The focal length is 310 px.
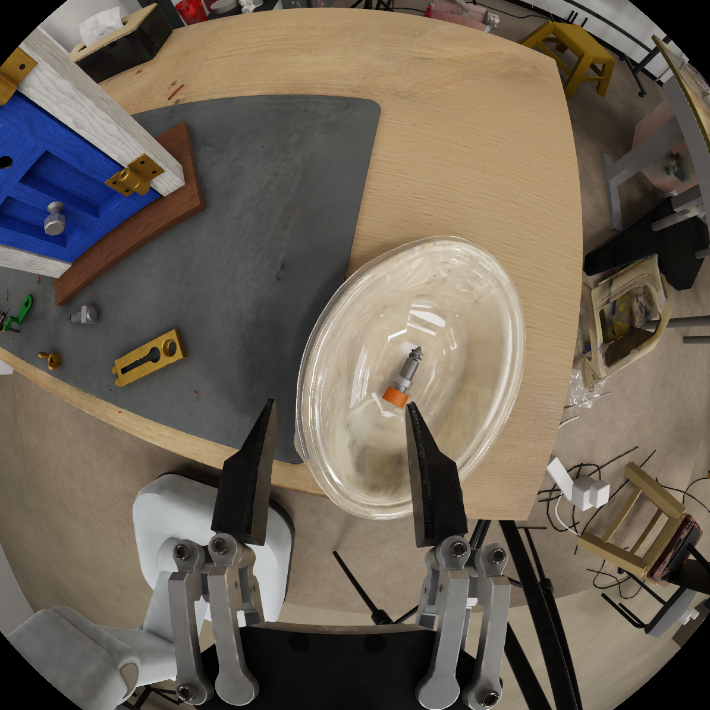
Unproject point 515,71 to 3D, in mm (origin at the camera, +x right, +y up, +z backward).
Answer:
(230, 397, -260)

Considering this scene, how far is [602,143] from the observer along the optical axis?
952 mm

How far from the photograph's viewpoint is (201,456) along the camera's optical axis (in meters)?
0.284

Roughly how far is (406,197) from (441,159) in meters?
0.065

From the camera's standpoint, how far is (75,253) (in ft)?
0.819

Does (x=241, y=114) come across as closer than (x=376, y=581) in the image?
Yes

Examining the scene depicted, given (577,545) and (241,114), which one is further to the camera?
(577,545)

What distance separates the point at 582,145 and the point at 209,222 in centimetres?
167.8

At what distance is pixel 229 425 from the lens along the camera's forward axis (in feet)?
0.915

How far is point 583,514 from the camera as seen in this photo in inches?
39.72

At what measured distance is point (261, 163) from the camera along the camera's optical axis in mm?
271

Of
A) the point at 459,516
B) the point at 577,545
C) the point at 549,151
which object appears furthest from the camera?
the point at 577,545

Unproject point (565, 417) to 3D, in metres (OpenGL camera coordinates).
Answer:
(0.827, -0.246, -1.000)

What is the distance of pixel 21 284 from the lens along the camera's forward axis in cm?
28.4

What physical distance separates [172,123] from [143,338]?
0.285 metres

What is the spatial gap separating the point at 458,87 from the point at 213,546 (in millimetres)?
465

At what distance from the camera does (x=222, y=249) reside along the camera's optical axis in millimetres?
274
